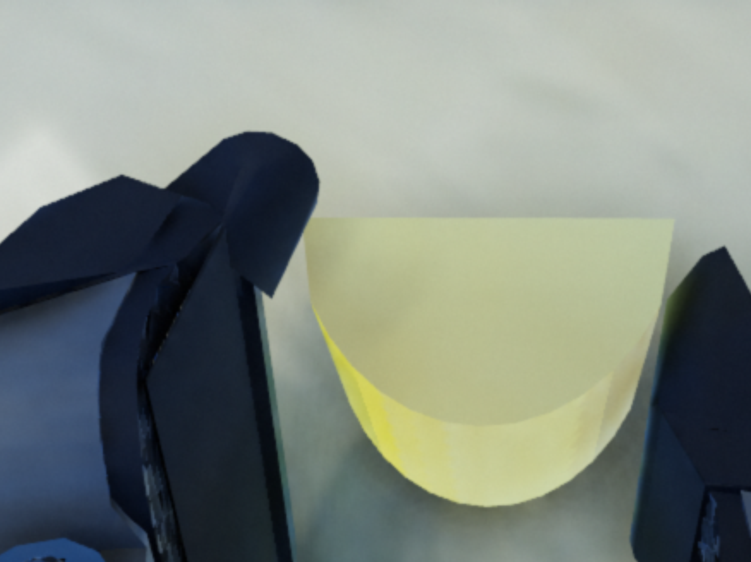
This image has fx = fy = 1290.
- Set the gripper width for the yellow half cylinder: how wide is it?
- 0.029 m, roughly.
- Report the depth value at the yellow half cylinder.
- Depth: 0.113 m.
